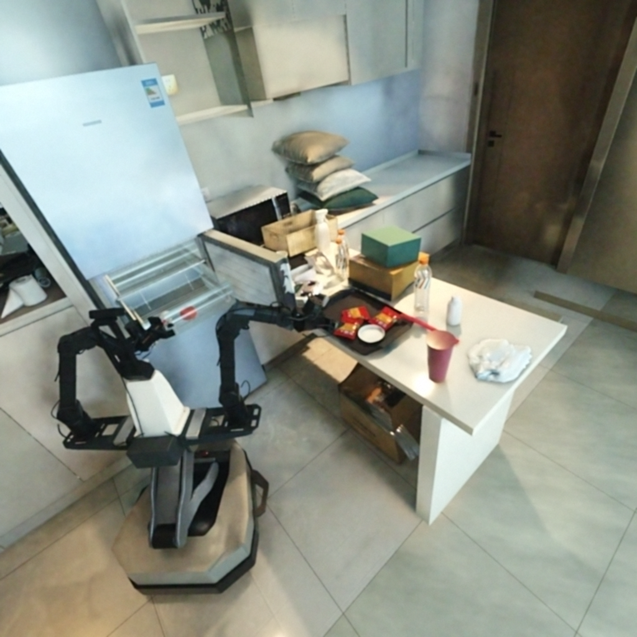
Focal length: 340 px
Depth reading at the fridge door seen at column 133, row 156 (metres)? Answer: roughly 1.37 m
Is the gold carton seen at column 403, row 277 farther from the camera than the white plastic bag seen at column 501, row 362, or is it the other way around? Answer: the gold carton
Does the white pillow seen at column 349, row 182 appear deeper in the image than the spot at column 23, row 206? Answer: yes
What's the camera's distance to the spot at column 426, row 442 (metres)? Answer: roughly 1.23 m
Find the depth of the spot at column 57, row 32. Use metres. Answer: roughly 1.57 m
